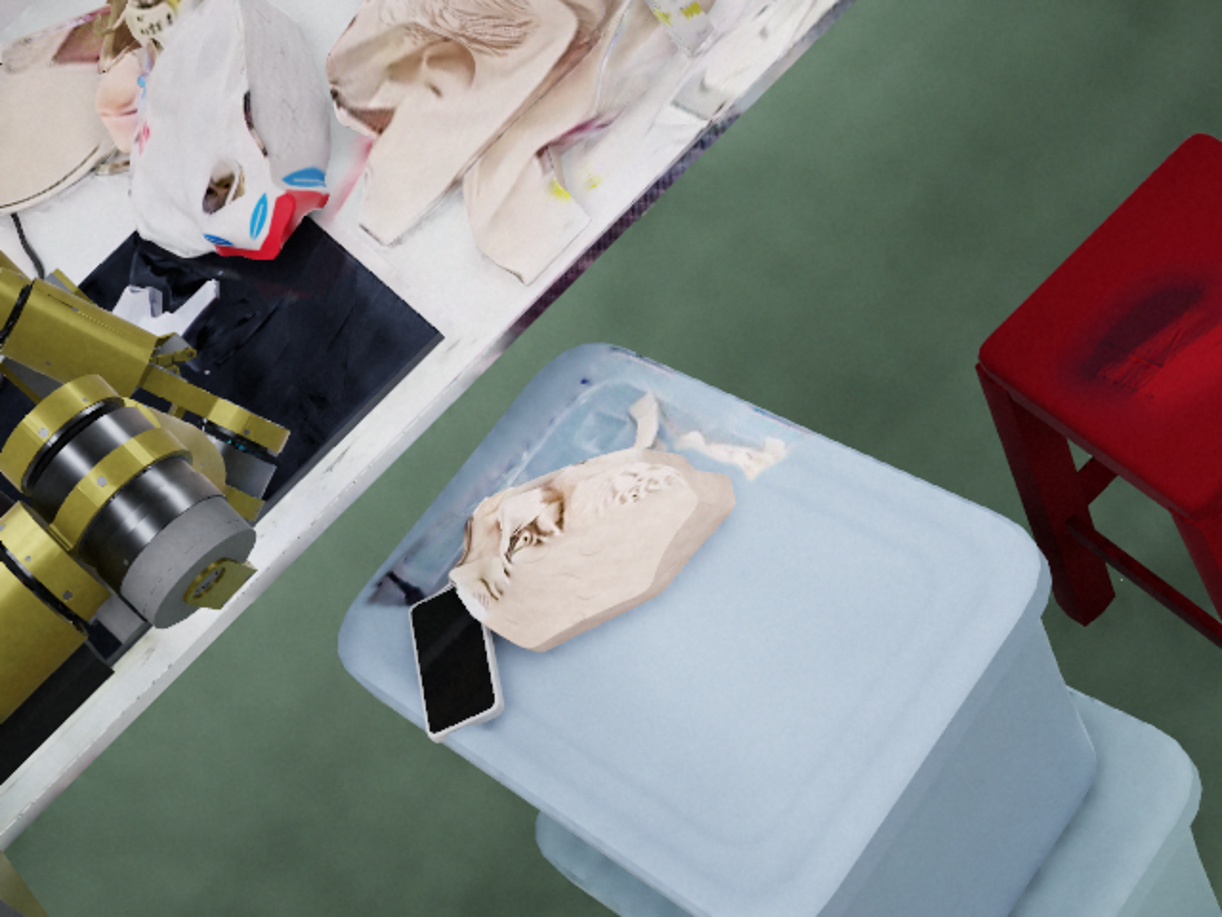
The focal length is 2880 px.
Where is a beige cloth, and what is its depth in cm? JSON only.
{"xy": [627, 537], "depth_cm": 242.6}
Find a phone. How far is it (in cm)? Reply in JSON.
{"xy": [468, 661], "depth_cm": 245.8}
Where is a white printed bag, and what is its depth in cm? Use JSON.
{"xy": [226, 81], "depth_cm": 269.2}
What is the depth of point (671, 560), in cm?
242.8
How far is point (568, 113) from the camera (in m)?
2.568
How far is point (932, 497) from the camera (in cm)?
234.8
